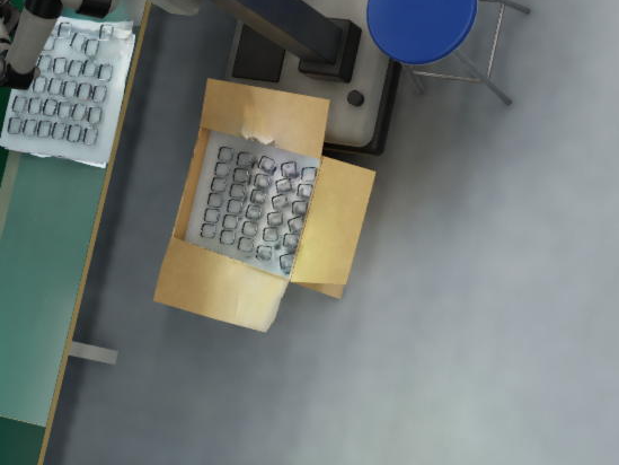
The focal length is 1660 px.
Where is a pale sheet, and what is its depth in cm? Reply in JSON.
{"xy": [123, 51], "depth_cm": 421.2}
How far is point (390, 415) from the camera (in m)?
4.490
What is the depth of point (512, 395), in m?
4.367
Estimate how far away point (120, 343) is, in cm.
486.9
